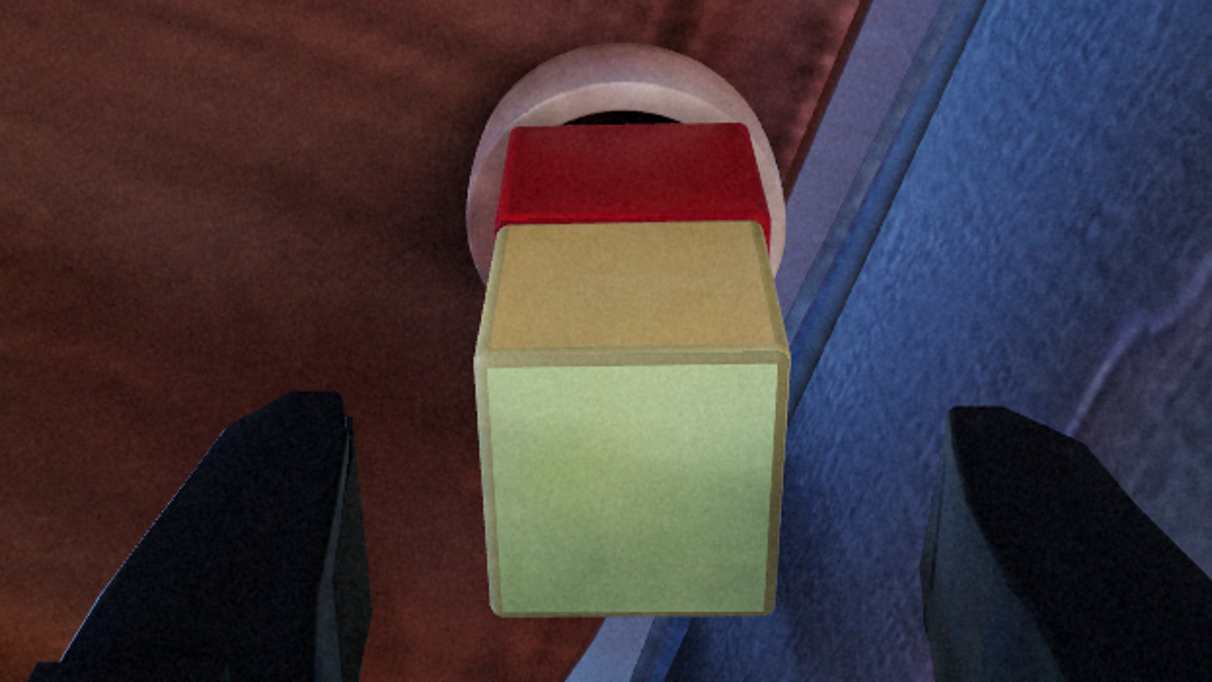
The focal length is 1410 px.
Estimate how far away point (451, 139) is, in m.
0.198
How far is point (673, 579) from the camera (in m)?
0.138
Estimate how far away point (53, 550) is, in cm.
22.9
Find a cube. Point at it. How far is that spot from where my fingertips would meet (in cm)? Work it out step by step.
Where the fingertips would meet: at (646, 513), depth ≈ 13.2 cm
Cube: at (605, 338), depth ≈ 13.0 cm
Forward = object depth − fingertip depth = 13.0 − 13.2 = -0.2 cm
Right of the fingertips ≈ -0.4 cm
Down from the fingertips ≈ -1.7 cm
Distance = √(forward² + right² + down²) = √((-0.2)² + (-0.4)² + (-1.7)²) = 1.8 cm
